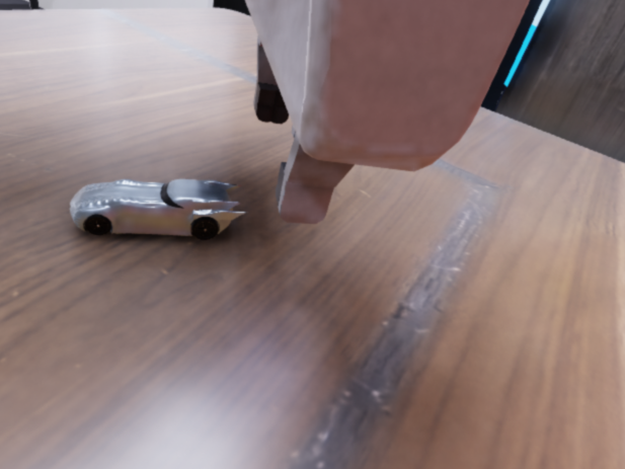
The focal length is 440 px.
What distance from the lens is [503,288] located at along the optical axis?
23.2 centimetres

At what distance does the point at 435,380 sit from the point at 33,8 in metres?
1.964

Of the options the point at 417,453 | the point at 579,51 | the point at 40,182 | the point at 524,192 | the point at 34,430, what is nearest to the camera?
the point at 34,430

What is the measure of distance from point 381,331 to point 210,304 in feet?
0.239

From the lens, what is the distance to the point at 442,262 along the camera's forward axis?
0.783 ft

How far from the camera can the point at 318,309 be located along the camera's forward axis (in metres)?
0.189

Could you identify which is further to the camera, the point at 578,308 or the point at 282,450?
the point at 578,308

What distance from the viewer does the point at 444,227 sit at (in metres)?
0.270

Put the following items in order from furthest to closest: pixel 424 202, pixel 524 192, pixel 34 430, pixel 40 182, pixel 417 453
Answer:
pixel 524 192, pixel 424 202, pixel 40 182, pixel 417 453, pixel 34 430

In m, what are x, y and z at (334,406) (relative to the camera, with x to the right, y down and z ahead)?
(0.008, 0.060, 0.153)

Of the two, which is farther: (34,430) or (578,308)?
(578,308)

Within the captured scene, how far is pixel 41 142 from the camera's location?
9.69 inches

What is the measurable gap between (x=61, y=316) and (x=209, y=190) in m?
0.083

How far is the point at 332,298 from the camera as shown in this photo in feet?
0.646

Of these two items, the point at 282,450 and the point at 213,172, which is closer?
the point at 282,450

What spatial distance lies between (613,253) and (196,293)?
0.900 feet

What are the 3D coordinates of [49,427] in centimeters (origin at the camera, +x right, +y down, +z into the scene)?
(-7.6, 5.6, 12.7)

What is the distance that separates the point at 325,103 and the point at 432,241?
181 millimetres

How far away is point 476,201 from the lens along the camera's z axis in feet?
1.019

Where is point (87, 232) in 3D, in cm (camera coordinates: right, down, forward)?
(-10.0, -0.1, 19.6)

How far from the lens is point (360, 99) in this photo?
9.0cm

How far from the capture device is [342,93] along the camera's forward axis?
8.8 centimetres
